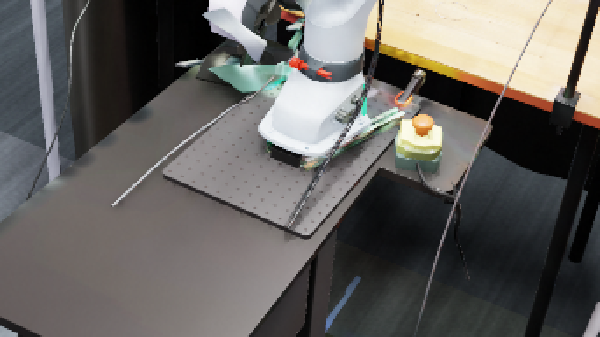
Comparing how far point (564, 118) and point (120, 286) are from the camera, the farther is point (564, 118).
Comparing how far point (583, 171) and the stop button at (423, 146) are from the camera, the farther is point (583, 171).
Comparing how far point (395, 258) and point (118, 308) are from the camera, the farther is point (395, 258).
